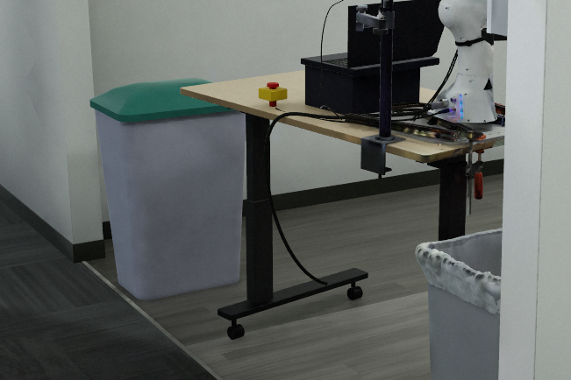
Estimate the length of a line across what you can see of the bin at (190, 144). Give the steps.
Physical span ≈ 85.0 cm
Edges: (163, 80), (196, 290)
Apparent span = √((196 - 163)² + (290 - 80)²) = 213 px
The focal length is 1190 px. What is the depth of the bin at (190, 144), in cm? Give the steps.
Distance = focal length · physical span / apparent span = 1190 · 85.0 / 213 = 474.9 cm
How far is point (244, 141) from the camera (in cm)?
472.9
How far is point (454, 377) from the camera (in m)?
3.09
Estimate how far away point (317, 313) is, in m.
4.55
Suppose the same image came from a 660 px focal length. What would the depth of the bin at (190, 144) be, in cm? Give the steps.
Distance = focal length · physical span / apparent span = 660 · 85.0 / 213 = 263.4 cm
